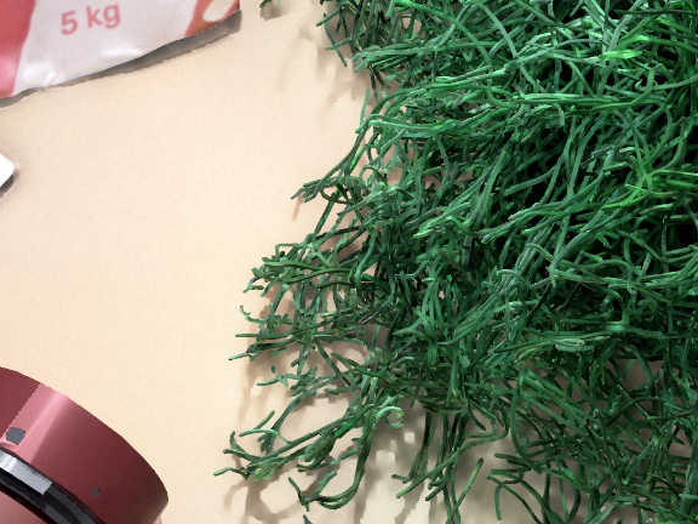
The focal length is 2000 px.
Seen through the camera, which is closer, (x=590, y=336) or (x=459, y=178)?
(x=590, y=336)

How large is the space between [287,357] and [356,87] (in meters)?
0.138

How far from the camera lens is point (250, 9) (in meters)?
0.924

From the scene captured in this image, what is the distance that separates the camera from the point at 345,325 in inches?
33.16

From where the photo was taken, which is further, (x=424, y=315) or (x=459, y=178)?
(x=459, y=178)

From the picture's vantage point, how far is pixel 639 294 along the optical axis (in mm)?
779

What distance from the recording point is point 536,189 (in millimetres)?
793

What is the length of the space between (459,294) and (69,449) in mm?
349

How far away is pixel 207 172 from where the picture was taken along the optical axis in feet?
2.890

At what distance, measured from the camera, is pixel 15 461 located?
17.53 inches

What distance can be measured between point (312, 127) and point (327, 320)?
103mm

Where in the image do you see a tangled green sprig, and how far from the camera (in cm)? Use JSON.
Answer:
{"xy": [503, 288], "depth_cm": 73.8}

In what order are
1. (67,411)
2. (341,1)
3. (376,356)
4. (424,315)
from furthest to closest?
(341,1), (376,356), (424,315), (67,411)

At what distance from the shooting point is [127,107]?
0.899m

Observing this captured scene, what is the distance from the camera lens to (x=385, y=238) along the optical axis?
804 mm

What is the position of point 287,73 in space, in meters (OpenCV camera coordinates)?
(-0.028, -0.085, 0.906)

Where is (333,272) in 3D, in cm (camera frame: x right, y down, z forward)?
(-0.6, 0.4, 80.5)

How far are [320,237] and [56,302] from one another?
0.379ft
